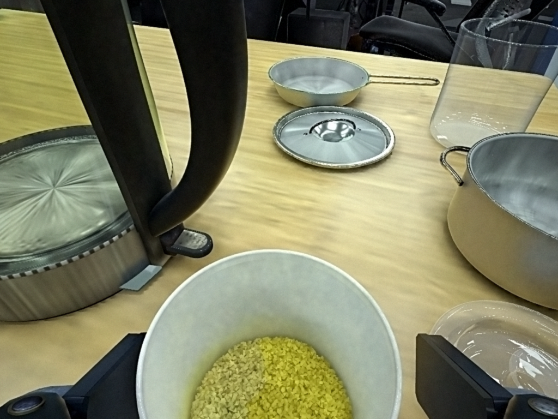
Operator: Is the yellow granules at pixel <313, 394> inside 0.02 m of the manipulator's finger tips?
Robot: No.
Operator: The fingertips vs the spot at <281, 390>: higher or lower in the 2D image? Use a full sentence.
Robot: In the 2D image, the fingertips appear higher than the spot at <281, 390>.
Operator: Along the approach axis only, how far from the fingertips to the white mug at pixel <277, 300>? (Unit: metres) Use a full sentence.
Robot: Ignoring sideways offset, the white mug at pixel <277, 300> is ahead of the fingertips along the tool axis by 0.016 m.
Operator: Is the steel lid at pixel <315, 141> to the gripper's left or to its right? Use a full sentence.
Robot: In the photo, the steel lid at pixel <315, 141> is found to the right of the gripper.
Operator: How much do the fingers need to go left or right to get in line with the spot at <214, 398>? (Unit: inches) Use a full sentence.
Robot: Centering the tool tip on the spot at <214, 398> calls for a sideways translation of 1.1 in to the left.
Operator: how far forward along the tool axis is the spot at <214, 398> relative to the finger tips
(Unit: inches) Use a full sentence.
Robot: The spot at <214, 398> lies ahead of the gripper tips, along the gripper axis, by 0.5 in.
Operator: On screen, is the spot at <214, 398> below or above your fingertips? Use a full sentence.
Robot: In the photo, the spot at <214, 398> is below the fingertips.
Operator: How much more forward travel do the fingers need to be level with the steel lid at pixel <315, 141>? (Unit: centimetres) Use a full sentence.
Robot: The forward offset of the steel lid at pixel <315, 141> from the gripper's fingertips along the approach axis is 20.6 cm.
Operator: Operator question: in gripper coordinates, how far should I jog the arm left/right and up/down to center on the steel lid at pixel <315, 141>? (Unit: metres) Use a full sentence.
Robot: The gripper should go 0.034 m to the right and 0.110 m up.
